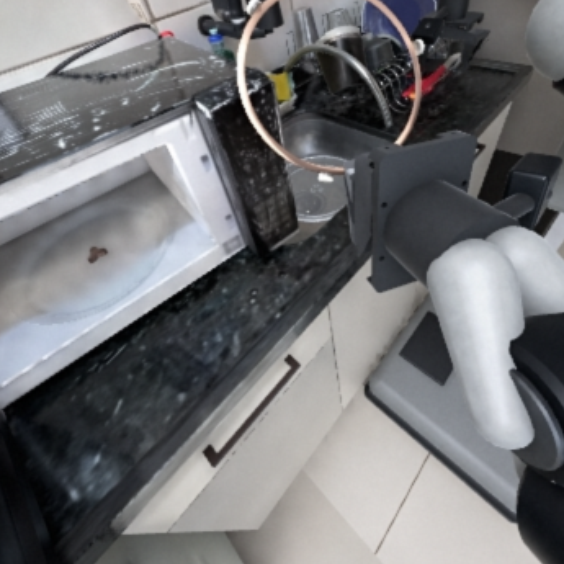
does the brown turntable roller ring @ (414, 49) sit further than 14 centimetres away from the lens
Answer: Yep
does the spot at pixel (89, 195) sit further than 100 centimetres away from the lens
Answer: Nope
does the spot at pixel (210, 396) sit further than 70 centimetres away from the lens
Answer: Nope
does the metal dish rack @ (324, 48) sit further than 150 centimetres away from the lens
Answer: Nope
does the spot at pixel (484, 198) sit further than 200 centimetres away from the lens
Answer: Nope
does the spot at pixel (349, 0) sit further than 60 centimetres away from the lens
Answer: Yep
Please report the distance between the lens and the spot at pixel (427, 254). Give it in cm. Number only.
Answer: 15.6
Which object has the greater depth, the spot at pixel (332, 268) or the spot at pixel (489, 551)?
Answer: spot at pixel (489, 551)
